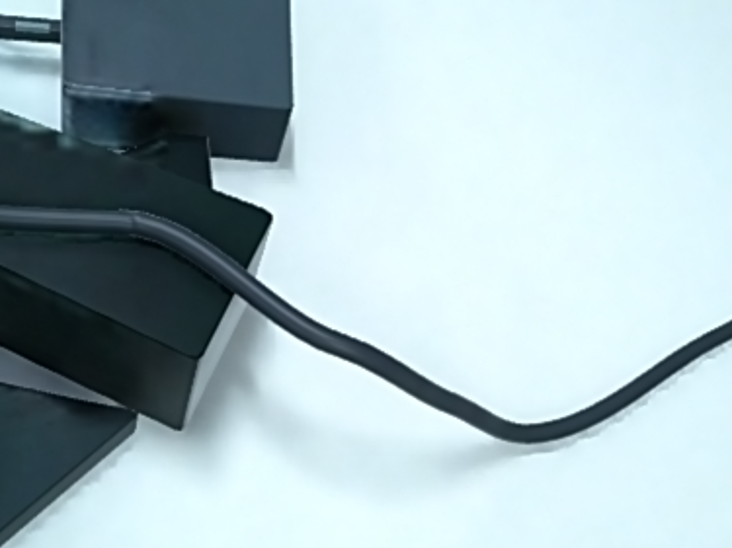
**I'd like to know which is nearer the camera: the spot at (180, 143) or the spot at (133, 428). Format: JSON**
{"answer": "spot at (133, 428)"}

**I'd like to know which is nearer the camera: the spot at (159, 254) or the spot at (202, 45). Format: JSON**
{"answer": "spot at (159, 254)"}

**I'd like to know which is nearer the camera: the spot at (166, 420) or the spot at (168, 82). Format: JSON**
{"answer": "spot at (166, 420)"}

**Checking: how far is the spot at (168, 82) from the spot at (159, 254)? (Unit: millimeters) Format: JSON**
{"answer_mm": 105}

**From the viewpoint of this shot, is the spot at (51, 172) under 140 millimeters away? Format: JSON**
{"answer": false}

